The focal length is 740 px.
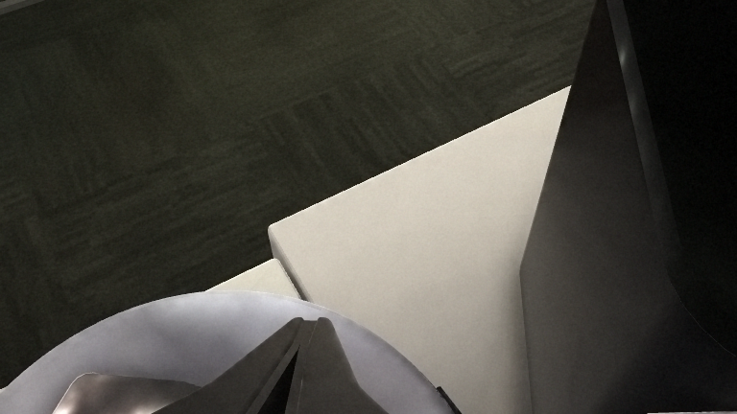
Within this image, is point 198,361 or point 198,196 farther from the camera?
point 198,196

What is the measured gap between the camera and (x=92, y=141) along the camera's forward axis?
1.686 metres

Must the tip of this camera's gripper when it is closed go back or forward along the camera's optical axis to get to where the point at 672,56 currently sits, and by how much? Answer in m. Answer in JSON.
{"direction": "forward", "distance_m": 0.019}

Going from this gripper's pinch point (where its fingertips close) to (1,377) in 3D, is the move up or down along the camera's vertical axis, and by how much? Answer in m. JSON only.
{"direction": "down", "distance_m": 0.296}

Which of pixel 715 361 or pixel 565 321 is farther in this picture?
pixel 565 321

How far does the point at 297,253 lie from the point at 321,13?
1.713 meters

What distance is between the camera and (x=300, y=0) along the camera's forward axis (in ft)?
6.419

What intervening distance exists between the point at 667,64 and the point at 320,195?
147.8 cm

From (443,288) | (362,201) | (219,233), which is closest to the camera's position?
(443,288)

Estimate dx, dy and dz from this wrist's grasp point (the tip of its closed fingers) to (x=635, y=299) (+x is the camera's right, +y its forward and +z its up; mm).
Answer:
(63, 35, 2)

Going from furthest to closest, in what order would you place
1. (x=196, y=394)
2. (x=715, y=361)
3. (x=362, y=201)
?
(x=362, y=201), (x=715, y=361), (x=196, y=394)

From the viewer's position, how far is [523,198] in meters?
0.314

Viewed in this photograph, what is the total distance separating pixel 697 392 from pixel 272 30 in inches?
72.90

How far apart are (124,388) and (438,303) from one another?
0.484 ft

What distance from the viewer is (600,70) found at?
6.98 inches

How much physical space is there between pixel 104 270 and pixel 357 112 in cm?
66.5

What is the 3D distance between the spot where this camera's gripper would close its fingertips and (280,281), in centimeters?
18.0

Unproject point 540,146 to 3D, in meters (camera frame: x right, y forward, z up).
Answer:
(0.077, 0.330, 0.027)

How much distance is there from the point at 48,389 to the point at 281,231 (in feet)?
0.471

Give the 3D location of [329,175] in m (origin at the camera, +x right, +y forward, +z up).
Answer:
(-0.086, 1.631, 0.069)

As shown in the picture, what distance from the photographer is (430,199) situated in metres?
0.314

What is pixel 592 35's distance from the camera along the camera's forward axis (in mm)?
185

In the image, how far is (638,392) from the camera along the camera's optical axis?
15.1 centimetres

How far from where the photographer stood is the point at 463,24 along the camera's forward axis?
190.4 cm

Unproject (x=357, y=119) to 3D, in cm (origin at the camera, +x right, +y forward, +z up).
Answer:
(-2.6, 172.3, 20.5)

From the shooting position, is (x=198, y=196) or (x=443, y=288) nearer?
(x=443, y=288)

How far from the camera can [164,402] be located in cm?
16.1
